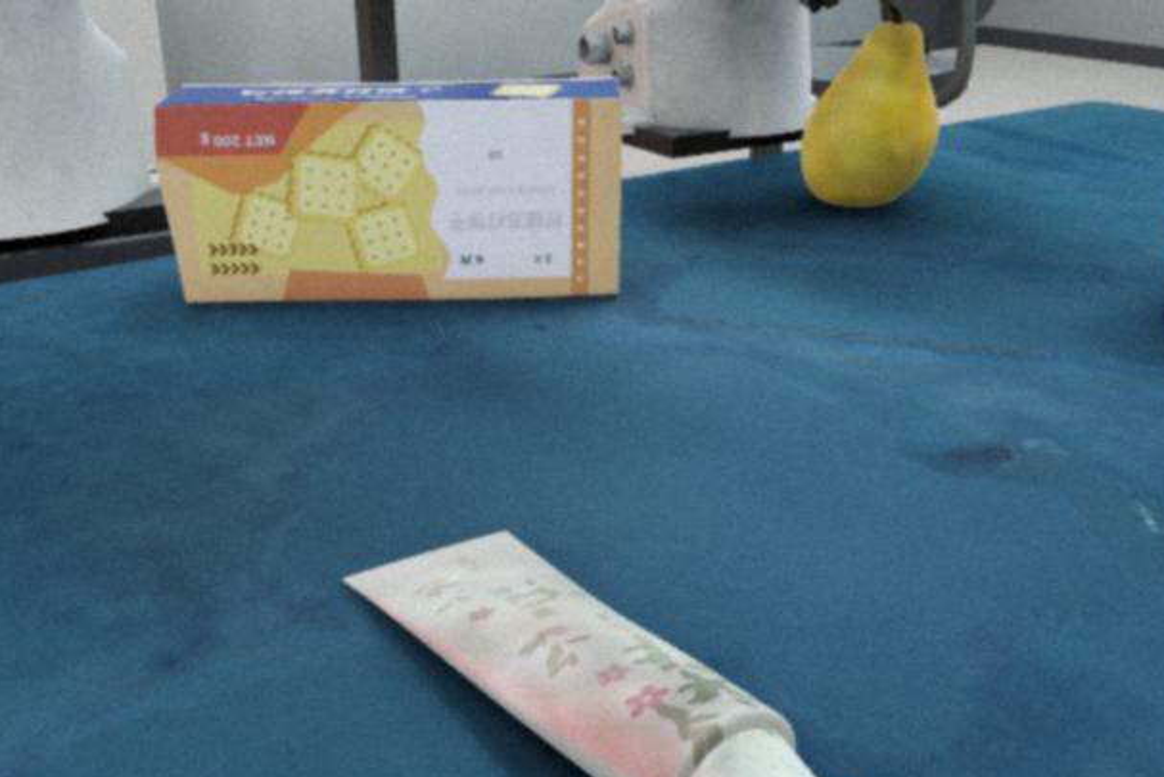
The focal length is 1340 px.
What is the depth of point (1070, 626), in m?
0.365
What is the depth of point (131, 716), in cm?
32.7
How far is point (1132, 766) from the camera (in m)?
0.310
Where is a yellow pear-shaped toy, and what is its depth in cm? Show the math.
Pixel: (879, 131)
Edges: (830, 203), (924, 48)
Span in the image = sqrt((924 - 830)^2 + (203 - 48)^2) = 181 px
Physical span: about 9.9 cm
Depth = focal length * physical span / span in the image = 1340 * 9.9 / 181 = 73.3 cm
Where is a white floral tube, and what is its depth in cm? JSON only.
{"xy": [501, 586], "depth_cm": 36.0}
